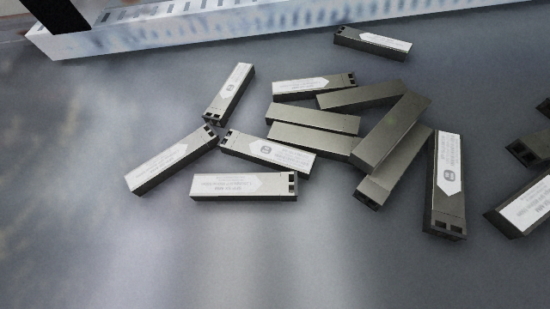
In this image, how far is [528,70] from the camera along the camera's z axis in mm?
152

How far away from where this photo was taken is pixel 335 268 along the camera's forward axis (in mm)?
103

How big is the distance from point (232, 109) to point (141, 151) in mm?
66

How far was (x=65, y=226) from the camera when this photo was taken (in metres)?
0.127

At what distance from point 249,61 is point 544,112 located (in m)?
0.194

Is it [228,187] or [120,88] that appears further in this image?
[120,88]

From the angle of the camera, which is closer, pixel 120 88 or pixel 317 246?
pixel 317 246

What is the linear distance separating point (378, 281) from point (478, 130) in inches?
4.20

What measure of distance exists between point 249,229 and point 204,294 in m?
0.034

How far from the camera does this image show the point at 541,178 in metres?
0.105

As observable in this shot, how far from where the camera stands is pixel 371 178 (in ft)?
0.374

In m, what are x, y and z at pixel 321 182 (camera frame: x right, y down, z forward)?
(0.026, 0.015, 0.125)

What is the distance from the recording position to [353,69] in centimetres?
17.0

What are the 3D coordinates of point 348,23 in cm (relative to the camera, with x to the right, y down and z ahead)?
(6.5, -11.7, 20.1)

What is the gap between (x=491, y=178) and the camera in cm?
11.7

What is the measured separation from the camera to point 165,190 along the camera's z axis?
0.132 metres

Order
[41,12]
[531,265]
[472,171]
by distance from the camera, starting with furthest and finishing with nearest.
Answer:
[41,12]
[472,171]
[531,265]
